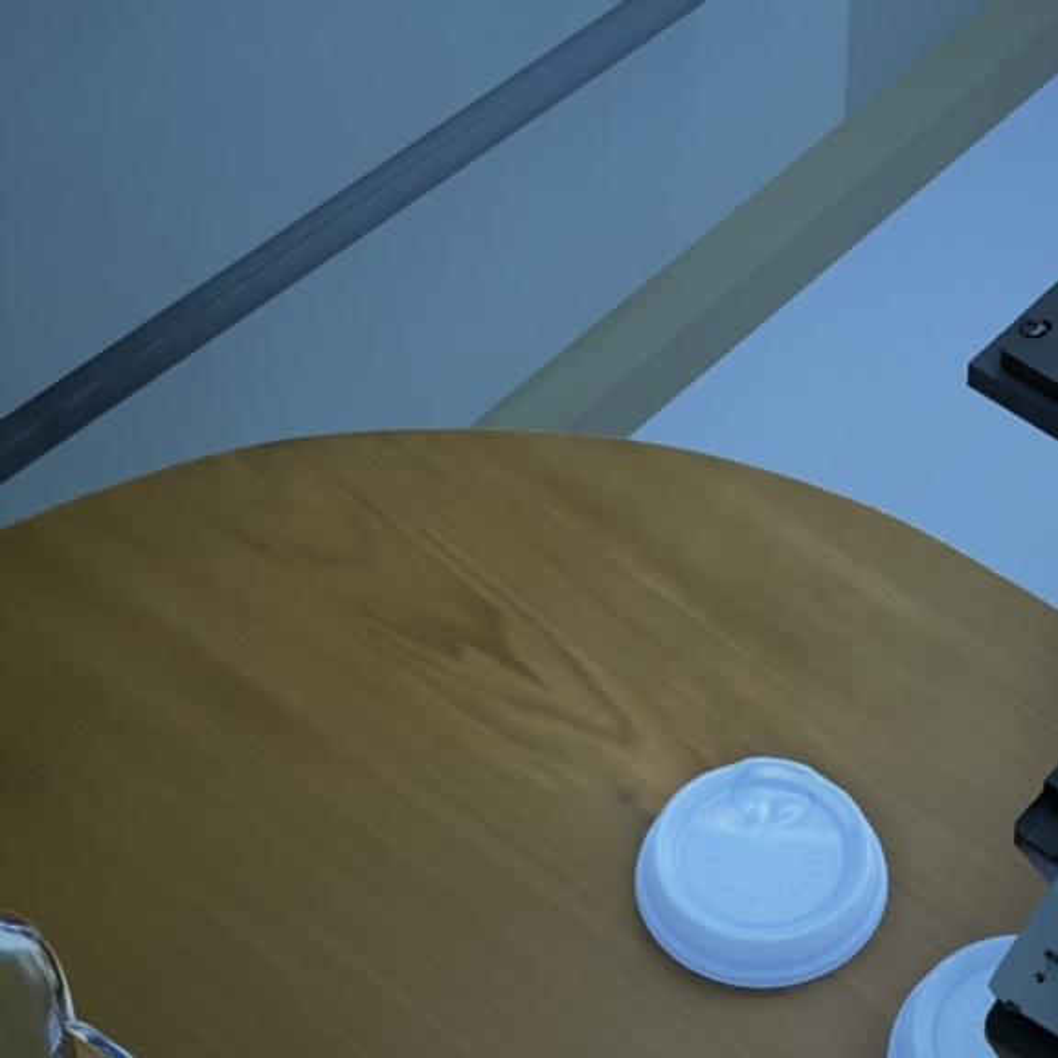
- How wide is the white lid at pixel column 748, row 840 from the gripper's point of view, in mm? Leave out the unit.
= 78
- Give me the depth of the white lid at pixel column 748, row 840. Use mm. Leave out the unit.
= 1080
